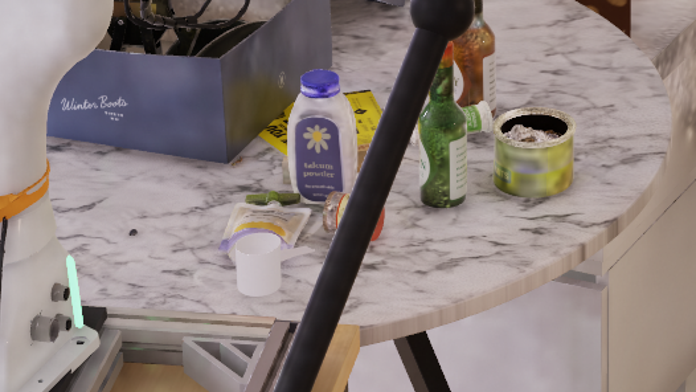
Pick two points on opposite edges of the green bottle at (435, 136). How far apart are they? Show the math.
Actual span ≈ 4.9 cm
Edge pixels: (418, 136), (467, 136)
Span in pixels = 467 − 418 = 49 px
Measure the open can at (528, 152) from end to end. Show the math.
Actual span ≈ 8.2 cm
Edge pixels: (493, 152), (573, 152)
Span in pixels = 573 − 493 = 80 px
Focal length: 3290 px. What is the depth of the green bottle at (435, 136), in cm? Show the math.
Depth = focal length × actual span / span in pixels = 3290 × 4.9 / 49 = 329.0 cm
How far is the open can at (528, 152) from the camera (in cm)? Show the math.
Depth = focal length × actual span / span in pixels = 3290 × 8.2 / 80 = 337.2 cm
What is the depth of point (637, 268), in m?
4.075
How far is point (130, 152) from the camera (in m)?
3.504
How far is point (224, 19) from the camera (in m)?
3.651
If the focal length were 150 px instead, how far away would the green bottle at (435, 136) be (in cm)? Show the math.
Depth = focal length × actual span / span in pixels = 150 × 4.9 / 49 = 15.0 cm
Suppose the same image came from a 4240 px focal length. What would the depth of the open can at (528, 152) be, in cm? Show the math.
Depth = focal length × actual span / span in pixels = 4240 × 8.2 / 80 = 434.6 cm
